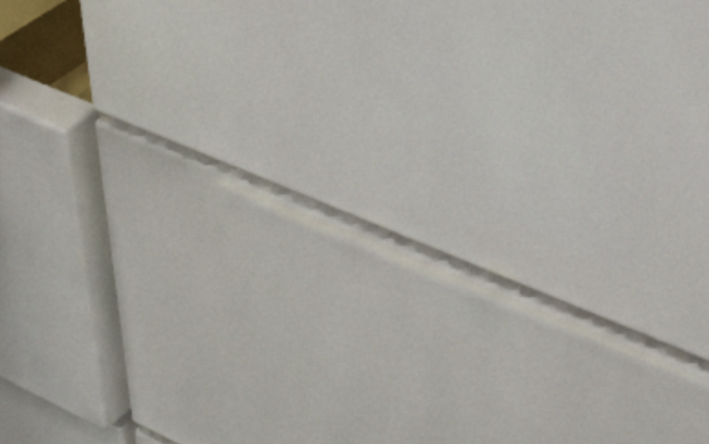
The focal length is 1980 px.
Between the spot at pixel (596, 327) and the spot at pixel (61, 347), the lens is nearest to the spot at pixel (596, 327).
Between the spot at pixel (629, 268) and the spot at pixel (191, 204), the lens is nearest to the spot at pixel (629, 268).
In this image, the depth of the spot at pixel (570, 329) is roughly 23 in.
